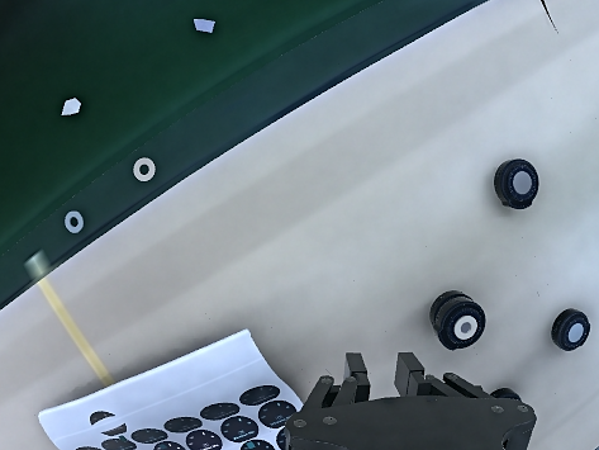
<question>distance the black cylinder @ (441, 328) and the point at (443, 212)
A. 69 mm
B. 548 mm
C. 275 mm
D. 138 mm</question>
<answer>A. 69 mm</answer>
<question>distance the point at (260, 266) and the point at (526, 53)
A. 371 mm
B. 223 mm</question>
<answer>B. 223 mm</answer>
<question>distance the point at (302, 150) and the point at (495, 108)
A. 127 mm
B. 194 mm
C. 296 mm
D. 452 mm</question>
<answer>A. 127 mm</answer>
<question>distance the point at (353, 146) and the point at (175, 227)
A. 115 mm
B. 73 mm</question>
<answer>A. 115 mm</answer>
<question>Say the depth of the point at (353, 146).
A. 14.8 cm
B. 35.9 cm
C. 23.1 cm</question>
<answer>C. 23.1 cm</answer>
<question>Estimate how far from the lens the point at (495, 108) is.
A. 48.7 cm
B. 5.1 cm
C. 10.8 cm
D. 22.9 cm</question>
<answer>D. 22.9 cm</answer>
